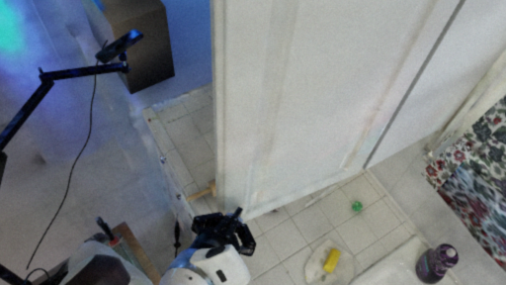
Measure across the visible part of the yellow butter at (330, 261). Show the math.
Real span ≈ 7.6 cm
Endpoints: (326, 271), (336, 249)
Span in pixels = sqrt((336 - 326)^2 + (271 - 249)^2) = 24 px
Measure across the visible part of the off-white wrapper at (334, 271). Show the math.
Real span ≈ 14.2 cm
Endpoints: (311, 256), (349, 281)
Span in pixels = sqrt((349 - 311)^2 + (281 - 256)^2) = 45 px
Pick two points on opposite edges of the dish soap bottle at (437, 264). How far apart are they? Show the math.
Real span ≈ 9.5 cm
Endpoints: (424, 251), (446, 273)
Span in pixels = sqrt((446 - 424)^2 + (273 - 251)^2) = 31 px
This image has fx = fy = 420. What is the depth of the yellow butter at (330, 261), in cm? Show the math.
Distance from the camera = focal length * real span / span in pixels = 420 * 7.6 / 24 = 133.0 cm
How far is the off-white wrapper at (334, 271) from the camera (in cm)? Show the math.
Distance from the camera = focal length * real span / span in pixels = 420 * 14.2 / 45 = 132.5 cm
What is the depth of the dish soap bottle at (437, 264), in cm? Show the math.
Distance from the camera = focal length * real span / span in pixels = 420 * 9.5 / 31 = 128.7 cm
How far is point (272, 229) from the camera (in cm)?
143.4
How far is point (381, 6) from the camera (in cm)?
51.9
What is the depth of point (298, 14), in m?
0.459
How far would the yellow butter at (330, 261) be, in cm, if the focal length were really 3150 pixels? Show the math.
Distance from the camera = focal length * real span / span in pixels = 3150 * 7.6 / 24 = 997.5 cm
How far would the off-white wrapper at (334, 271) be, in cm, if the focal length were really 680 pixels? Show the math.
Distance from the camera = focal length * real span / span in pixels = 680 * 14.2 / 45 = 214.6 cm
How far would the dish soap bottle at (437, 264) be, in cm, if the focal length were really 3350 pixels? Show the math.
Distance from the camera = focal length * real span / span in pixels = 3350 * 9.5 / 31 = 1026.6 cm
